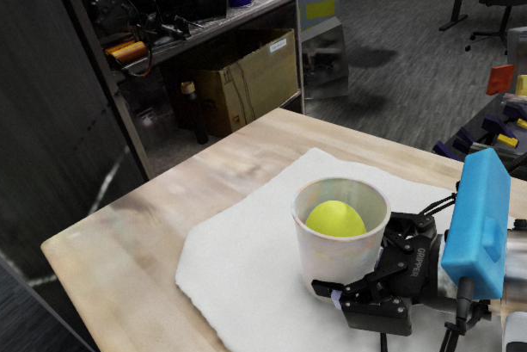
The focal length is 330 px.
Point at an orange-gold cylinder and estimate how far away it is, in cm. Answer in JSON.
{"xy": [126, 54], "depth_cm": 82.1}
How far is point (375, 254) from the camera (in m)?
0.332
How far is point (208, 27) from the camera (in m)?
1.063
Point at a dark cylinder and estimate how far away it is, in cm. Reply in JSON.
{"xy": [189, 97], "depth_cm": 115.5}
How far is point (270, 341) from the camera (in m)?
0.353
